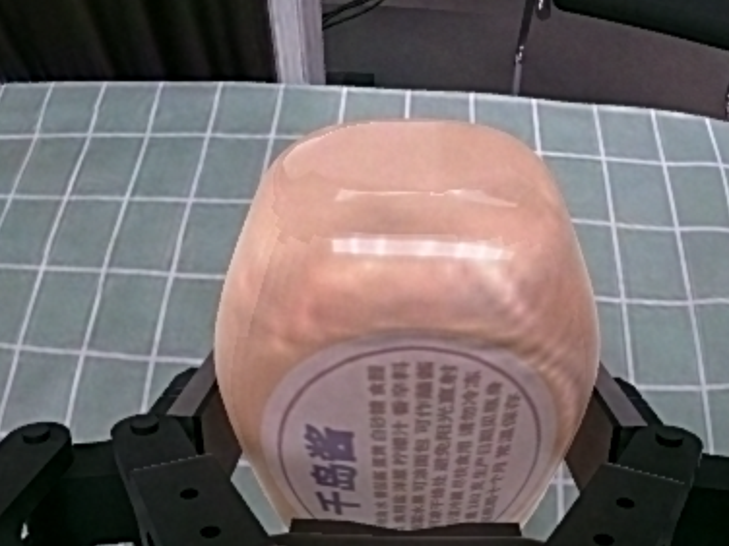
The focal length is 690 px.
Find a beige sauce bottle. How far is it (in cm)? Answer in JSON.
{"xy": [439, 252], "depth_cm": 9.3}
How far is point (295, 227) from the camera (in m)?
0.096
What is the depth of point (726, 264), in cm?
35.7
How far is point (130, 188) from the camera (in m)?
0.368
